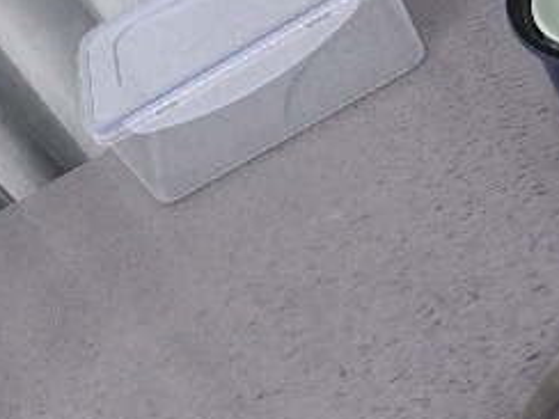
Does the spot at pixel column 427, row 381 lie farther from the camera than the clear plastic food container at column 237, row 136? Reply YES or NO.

NO

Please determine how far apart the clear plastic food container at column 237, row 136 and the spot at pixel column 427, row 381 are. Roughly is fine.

about 24 cm

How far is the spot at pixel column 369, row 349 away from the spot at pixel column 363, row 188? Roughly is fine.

about 12 cm

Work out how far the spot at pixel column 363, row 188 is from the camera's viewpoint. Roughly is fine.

about 71 cm

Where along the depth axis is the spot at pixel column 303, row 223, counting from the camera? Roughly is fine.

about 71 cm

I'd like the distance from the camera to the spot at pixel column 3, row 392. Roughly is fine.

about 74 cm

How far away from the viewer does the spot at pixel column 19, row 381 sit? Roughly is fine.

about 74 cm

